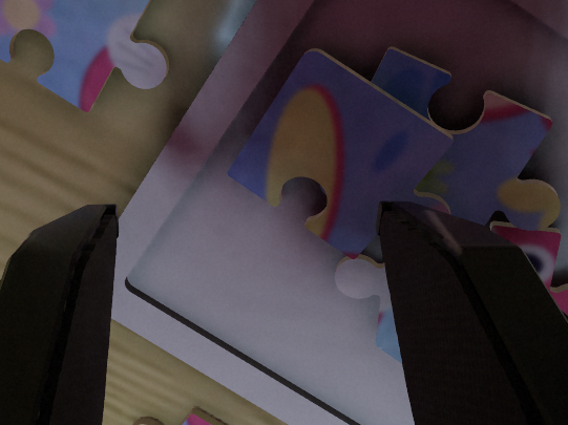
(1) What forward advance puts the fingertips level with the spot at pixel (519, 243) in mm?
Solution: 14mm
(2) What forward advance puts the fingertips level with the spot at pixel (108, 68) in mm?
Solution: 36mm
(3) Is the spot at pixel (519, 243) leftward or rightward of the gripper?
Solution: right
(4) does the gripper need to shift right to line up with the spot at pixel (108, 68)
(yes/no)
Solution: no
